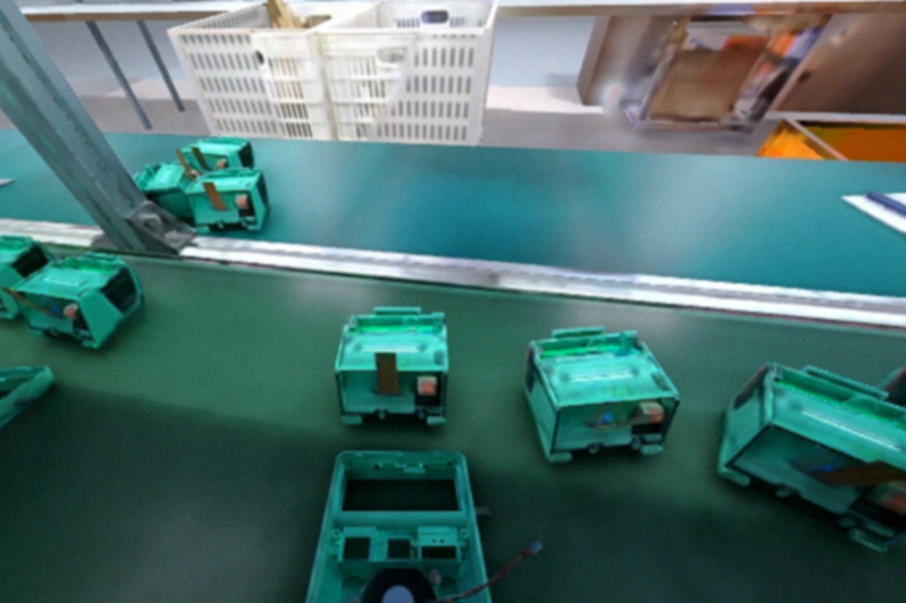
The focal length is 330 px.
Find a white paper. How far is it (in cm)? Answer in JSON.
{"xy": [879, 211], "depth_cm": 36.8}
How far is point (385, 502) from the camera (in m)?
0.205
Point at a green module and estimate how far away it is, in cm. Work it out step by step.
Pixel: (632, 410)
Endpoints: (595, 326), (605, 455)
Size in pixels = √((605 - 595)² + (455 - 326)²) = 129 px
Physical size ≈ 8.4 cm
Depth = focal length × physical size / size in pixels = 330 × 8.4 / 129 = 21.5 cm
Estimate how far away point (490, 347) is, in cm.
27.9
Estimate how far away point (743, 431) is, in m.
0.196
